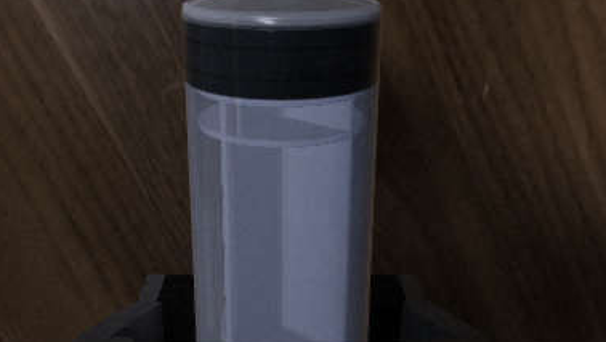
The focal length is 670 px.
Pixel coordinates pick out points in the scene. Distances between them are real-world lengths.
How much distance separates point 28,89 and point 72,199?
0.047 m

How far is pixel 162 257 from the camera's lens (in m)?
0.273

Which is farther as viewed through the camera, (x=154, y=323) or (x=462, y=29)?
(x=462, y=29)

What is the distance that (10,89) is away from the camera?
0.243m

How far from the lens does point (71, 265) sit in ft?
0.894

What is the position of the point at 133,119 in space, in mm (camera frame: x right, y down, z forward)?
(-64, -19, 250)

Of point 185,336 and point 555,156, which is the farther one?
point 555,156

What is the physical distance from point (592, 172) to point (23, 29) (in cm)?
22.3

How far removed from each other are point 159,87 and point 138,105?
0.011m

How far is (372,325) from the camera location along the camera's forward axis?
0.588ft

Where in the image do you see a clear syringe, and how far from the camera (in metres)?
[276,57], 0.137 metres

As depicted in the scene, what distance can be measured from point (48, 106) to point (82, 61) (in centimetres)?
2.2

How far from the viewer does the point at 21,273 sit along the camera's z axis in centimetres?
27.3

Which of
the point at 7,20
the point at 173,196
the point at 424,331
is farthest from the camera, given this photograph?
the point at 173,196

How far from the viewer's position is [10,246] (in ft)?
0.879

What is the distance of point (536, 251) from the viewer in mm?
279

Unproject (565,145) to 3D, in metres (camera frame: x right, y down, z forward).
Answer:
(0.101, -0.010, 0.261)

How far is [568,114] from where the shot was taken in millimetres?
257
